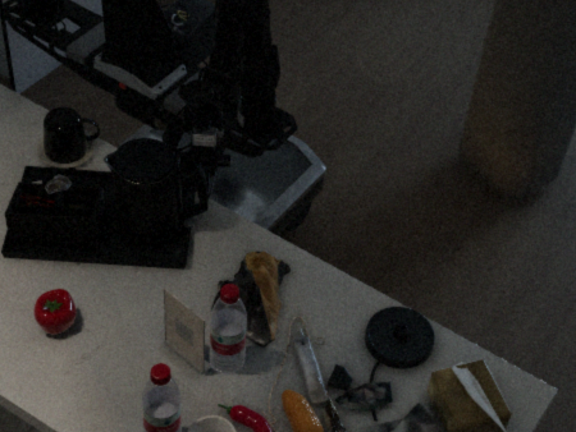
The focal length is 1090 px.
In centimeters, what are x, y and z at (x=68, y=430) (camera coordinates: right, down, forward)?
(-37.1, 36.4, 188.1)

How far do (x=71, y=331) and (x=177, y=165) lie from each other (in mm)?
362

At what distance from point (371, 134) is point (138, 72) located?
1317mm

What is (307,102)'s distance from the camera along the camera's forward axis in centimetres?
377.9

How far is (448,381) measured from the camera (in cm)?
191.6

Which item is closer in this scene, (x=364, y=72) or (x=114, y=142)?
(x=114, y=142)

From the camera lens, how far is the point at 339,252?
10.886ft

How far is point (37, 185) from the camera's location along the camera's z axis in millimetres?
2185

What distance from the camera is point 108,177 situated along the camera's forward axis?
228.3 centimetres

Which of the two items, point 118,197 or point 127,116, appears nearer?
point 118,197

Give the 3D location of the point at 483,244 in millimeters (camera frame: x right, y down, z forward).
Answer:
(609, 90, 3378)

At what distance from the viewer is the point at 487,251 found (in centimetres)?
336.0

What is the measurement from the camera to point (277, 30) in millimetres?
4046

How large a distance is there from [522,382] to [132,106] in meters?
1.20

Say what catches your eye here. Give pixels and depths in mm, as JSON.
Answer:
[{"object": "black kettle", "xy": [149, 217], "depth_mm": 2102}, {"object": "black divided box", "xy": [42, 223], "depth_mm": 2099}, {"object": "clear water bottle", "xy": [158, 413], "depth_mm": 1759}, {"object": "crumpled wrapper", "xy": [380, 395], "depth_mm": 1950}, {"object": "black tray", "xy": [109, 243], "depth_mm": 2166}]

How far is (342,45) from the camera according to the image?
13.161ft

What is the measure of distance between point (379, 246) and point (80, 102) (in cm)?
113.7

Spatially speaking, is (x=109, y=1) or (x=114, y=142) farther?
(x=114, y=142)
